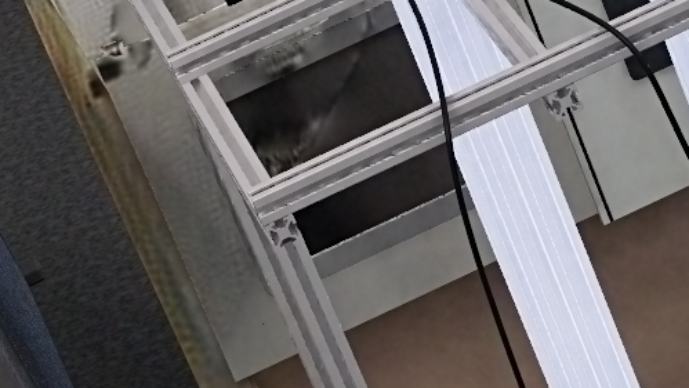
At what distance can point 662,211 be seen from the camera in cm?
351.6

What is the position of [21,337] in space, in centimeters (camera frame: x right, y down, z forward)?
(-28.1, 12.5, 361.4)

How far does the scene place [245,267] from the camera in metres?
3.378

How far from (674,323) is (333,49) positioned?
441mm

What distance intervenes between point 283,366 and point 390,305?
0.119m

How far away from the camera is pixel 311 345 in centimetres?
296.7

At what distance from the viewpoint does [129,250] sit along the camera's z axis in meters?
4.282

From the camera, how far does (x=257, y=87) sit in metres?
3.319

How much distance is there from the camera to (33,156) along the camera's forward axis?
179.68 inches

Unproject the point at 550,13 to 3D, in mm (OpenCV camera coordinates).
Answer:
(167, -147, 3362)

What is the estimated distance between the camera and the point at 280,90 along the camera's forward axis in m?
3.329

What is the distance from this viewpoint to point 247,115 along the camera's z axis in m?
3.330

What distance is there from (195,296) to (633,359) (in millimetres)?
417

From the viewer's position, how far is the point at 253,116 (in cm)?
333.2

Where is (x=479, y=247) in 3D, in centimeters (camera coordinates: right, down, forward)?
(11.2, 4.5, 342.3)
